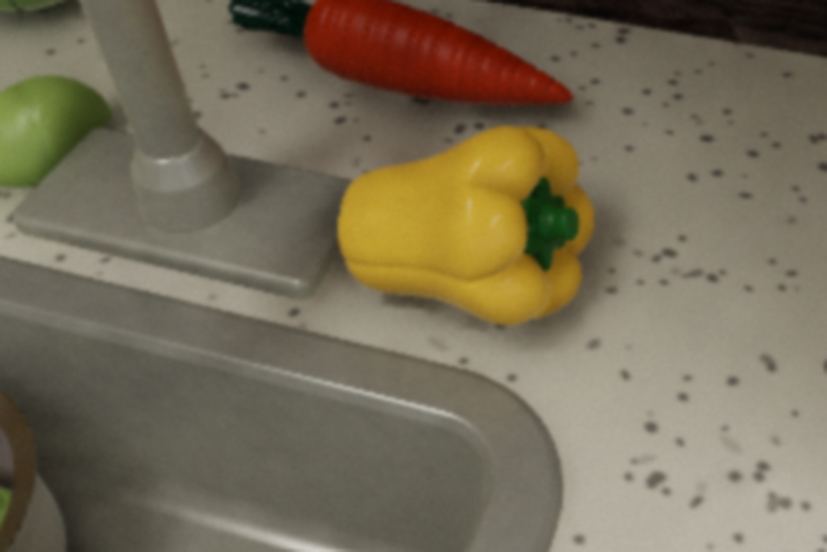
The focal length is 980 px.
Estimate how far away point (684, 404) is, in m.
0.252
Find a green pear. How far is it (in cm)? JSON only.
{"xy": [37, 124], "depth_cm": 30.2}
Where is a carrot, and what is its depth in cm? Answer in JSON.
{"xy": [375, 56], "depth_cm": 32.0}
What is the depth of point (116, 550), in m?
0.297
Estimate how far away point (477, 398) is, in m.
0.247
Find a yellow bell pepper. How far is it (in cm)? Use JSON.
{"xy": [480, 228], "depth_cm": 23.3}
